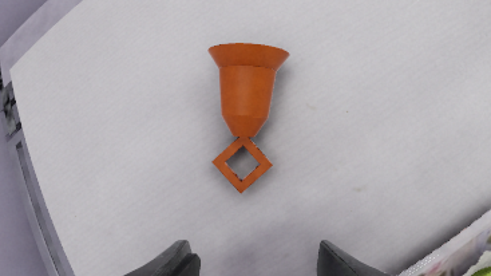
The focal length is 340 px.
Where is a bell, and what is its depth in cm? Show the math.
Location: (240, 97)
Opposite edges: (248, 43), (248, 185)
Size in the image = 185 - 43 = 142 px
Real size: about 7.6 cm
Depth = focal length * real size / size in the image = 340 * 7.6 / 142 = 18.2 cm
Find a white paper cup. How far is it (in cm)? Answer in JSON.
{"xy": [487, 257], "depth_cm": 14.7}
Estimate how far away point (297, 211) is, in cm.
18.9
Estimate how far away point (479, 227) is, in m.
0.156
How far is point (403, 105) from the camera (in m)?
0.187
